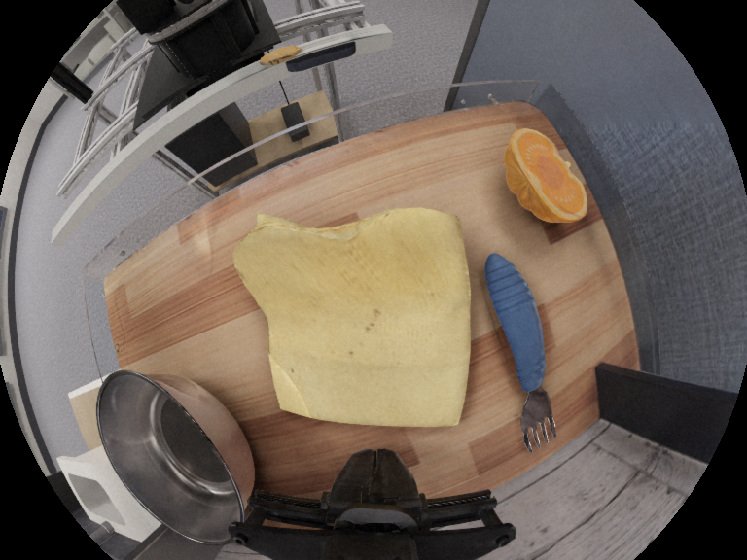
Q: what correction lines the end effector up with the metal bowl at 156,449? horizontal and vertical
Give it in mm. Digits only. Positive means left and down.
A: [167, 29]
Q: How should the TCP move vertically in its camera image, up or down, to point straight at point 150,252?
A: up
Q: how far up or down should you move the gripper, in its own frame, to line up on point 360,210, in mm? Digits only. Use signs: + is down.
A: -141
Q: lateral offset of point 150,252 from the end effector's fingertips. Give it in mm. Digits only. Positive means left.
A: 165
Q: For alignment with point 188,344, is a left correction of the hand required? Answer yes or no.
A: Yes
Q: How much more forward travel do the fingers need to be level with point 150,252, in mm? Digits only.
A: 12
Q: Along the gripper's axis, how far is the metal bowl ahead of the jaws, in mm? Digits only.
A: 7
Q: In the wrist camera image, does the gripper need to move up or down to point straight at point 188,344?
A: up
